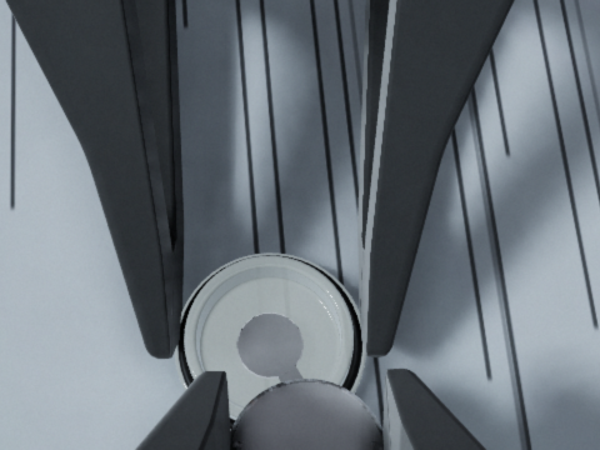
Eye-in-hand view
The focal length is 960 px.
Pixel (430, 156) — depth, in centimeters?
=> 12.1 cm from the camera.
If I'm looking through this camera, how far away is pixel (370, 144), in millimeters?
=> Pixel (370, 144) sits about 147 mm away.
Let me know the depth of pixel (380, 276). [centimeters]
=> Depth: 13.0 cm.
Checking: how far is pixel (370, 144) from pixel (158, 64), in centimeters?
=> approx 3.5 cm
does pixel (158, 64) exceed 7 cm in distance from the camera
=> Yes
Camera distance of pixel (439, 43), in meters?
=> 0.113 m, roughly.
